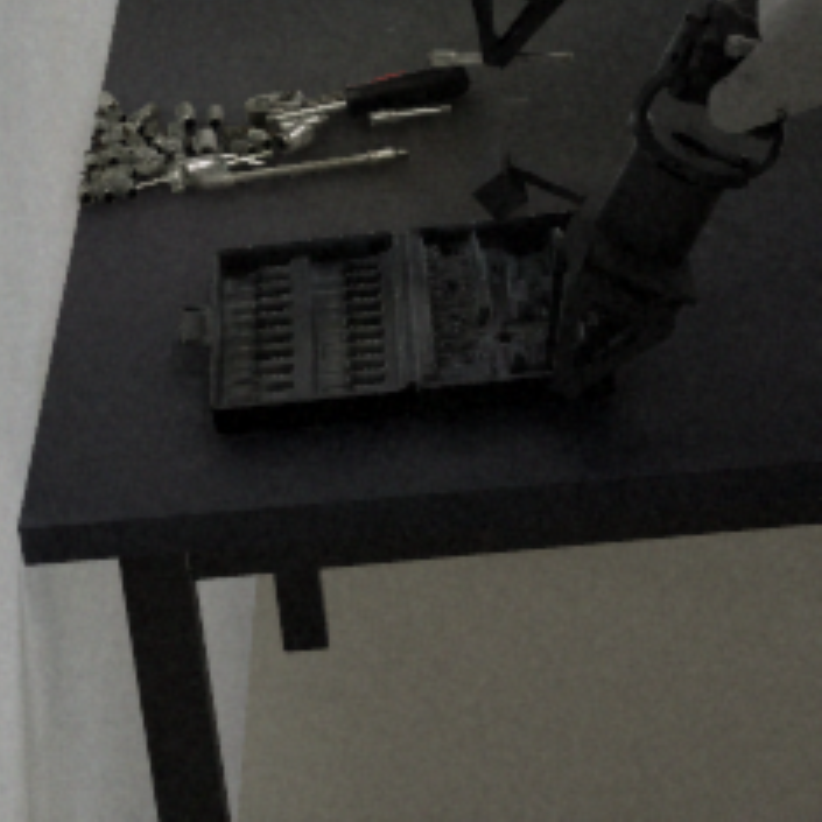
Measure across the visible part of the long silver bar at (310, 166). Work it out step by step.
Actual span ≈ 14.4 cm
Opposite edges: (196, 184), (409, 152)
Span in the image = √((409 - 196)² + (184 - 152)²) = 215 px
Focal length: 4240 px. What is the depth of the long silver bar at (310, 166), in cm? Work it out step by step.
Distance from the camera = focal length · actual span / span in the image = 4240 · 14.4 / 215 = 284.0 cm
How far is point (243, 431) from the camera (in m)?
2.510
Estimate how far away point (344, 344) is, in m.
2.586
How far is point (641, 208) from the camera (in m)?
2.403
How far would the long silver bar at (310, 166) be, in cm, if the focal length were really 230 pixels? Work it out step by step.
Distance from the camera = focal length · actual span / span in the image = 230 · 14.4 / 215 = 15.4 cm
